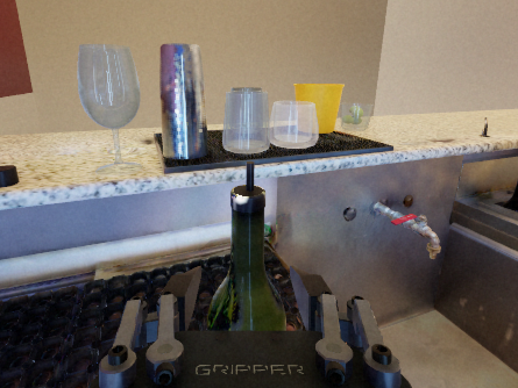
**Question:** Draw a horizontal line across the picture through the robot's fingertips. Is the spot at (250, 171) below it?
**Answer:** No

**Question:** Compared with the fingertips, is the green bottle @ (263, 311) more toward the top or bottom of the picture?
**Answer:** Bottom

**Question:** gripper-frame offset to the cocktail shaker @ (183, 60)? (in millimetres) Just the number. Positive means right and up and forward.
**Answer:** -92, 222, 245

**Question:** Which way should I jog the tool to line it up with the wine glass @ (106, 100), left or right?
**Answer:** left

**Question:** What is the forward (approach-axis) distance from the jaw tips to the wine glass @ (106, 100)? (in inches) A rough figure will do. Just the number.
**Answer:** 8

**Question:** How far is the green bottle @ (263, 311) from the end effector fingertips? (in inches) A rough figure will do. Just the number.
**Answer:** 2

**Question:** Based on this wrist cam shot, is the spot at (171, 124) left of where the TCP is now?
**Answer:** Yes

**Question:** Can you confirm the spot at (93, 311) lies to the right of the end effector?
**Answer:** No

